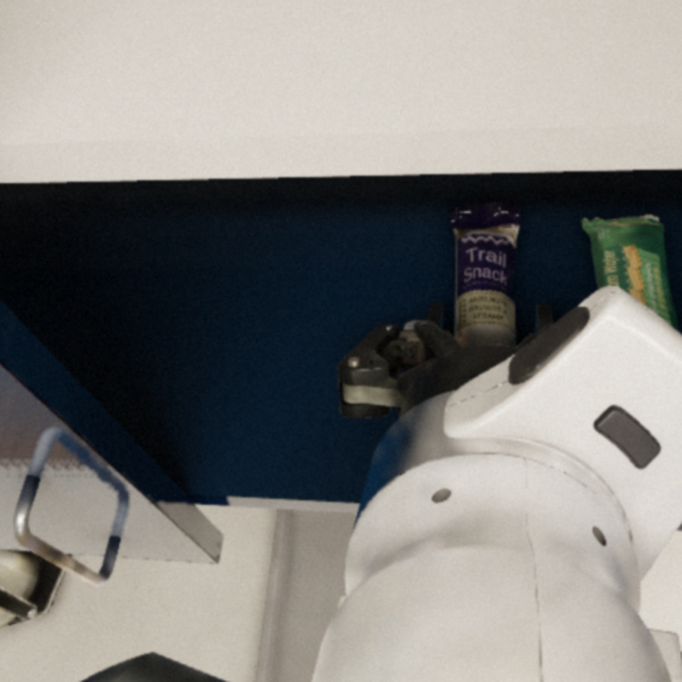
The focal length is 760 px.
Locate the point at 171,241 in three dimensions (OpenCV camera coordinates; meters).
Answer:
(-0.121, -0.071, 0.545)

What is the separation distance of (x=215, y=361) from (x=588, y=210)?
266 mm

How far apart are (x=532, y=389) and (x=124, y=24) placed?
0.19 metres

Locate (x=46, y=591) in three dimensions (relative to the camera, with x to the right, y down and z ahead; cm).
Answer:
(-41.2, 35.1, 109.1)

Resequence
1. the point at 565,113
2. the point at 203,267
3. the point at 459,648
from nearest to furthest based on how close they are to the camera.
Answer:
1. the point at 459,648
2. the point at 565,113
3. the point at 203,267

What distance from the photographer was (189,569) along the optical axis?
3.569 ft

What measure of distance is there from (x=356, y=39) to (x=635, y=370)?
135mm

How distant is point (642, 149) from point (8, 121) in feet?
0.65

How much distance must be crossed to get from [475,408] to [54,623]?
102.0 centimetres

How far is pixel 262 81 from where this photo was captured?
0.785ft

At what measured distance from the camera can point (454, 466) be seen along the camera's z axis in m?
0.22

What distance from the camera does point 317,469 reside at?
0.44m

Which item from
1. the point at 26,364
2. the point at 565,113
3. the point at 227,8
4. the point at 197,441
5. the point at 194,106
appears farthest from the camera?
the point at 197,441

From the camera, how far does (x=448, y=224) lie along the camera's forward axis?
517mm

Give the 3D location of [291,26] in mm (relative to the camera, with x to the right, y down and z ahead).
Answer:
(-17, -105, 251)

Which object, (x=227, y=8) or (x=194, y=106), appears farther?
(x=227, y=8)

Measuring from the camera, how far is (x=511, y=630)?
0.16 m

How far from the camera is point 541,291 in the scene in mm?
479

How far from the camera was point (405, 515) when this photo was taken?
212 millimetres

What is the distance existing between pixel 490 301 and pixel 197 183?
0.811ft

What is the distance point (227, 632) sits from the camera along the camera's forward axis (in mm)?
1038

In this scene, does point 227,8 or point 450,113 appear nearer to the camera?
point 450,113

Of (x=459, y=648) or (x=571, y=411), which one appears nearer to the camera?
(x=459, y=648)
